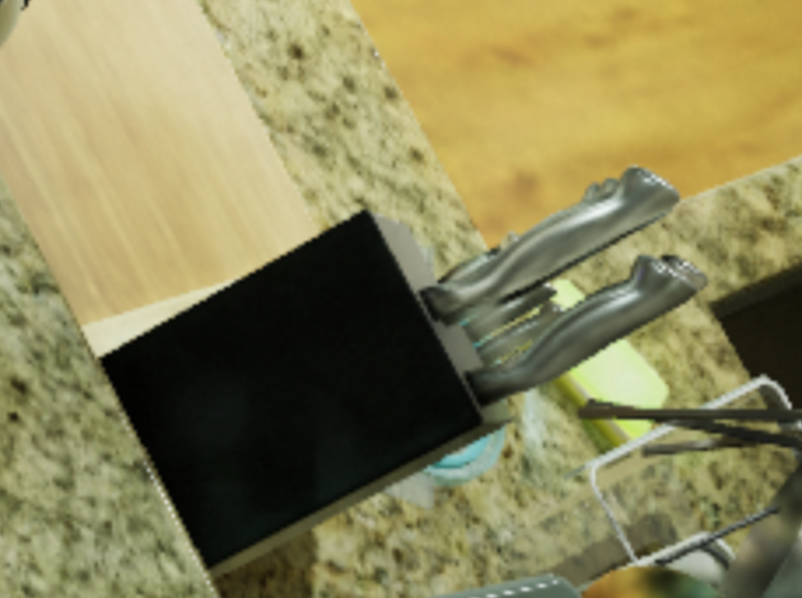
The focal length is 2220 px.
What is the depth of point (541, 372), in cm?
112.4
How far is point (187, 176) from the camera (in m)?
1.37
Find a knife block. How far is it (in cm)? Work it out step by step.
Pixel: (225, 396)
Edges: (354, 215), (475, 443)
Size in the image = sqrt((475 - 354)^2 + (443 - 215)^2) = 258 px
Actual size ≈ 13.6 cm
Depth = focal length * actual size / size in the image = 2220 * 13.6 / 258 = 117.0 cm
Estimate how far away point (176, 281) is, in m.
1.33
